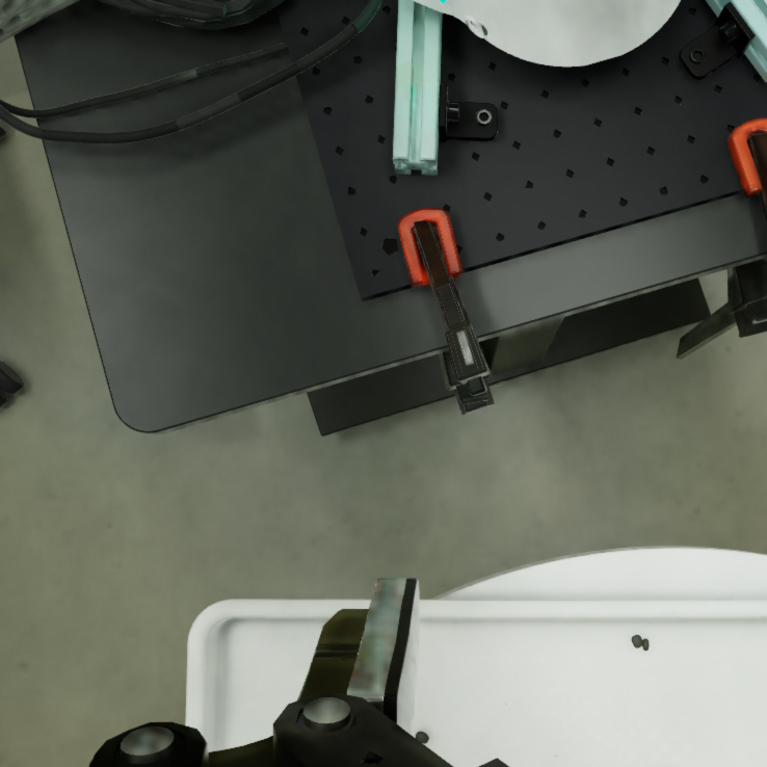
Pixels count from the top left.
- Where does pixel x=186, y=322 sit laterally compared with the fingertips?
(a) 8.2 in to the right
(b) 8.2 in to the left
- b
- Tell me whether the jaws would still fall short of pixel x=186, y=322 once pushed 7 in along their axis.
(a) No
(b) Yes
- b
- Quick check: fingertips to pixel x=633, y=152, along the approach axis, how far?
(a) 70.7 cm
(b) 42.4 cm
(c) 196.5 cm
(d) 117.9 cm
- b
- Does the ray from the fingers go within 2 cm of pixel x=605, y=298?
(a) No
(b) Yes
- a
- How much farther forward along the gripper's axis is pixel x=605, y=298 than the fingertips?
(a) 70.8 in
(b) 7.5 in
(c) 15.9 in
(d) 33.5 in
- c
